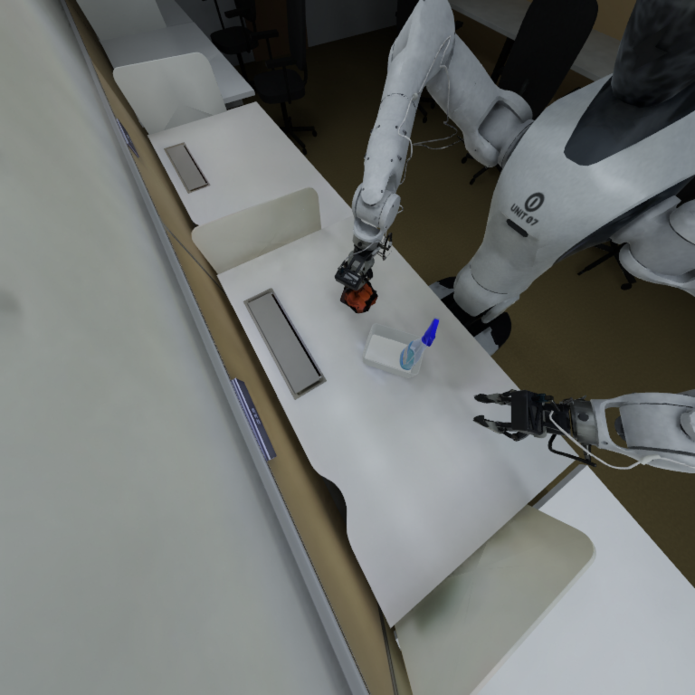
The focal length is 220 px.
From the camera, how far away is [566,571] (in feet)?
1.617

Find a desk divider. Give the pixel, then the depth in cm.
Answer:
(518,600), 49.4 cm

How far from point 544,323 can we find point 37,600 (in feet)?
8.089

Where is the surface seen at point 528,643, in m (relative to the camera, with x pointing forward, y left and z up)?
(0.581, -0.486, -0.798)

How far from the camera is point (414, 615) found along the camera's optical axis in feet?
1.941

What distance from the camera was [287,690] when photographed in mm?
282

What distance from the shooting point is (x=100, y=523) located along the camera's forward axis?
7.77 inches

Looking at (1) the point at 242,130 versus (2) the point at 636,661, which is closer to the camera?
(2) the point at 636,661

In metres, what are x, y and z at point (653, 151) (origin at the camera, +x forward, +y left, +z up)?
(0.384, -0.545, 0.348)

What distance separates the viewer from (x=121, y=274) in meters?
0.437

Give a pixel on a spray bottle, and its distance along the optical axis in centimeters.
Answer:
(414, 351), 71.7 centimeters

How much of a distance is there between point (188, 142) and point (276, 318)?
1546 mm

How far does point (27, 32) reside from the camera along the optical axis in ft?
2.171

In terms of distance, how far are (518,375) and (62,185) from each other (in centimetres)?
224.3

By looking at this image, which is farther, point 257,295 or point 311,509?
point 257,295

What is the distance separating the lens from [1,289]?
0.224 meters

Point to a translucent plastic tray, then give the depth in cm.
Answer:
[384,354], 86.5 cm

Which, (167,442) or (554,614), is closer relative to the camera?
(167,442)

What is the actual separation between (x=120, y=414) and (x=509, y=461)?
3.307 feet

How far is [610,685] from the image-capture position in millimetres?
557
